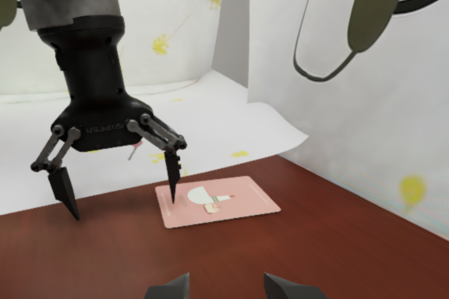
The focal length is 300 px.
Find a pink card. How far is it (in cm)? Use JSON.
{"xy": [198, 209], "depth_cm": 33.7}
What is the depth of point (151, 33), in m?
0.610
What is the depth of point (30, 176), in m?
0.348
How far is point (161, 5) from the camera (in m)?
0.581
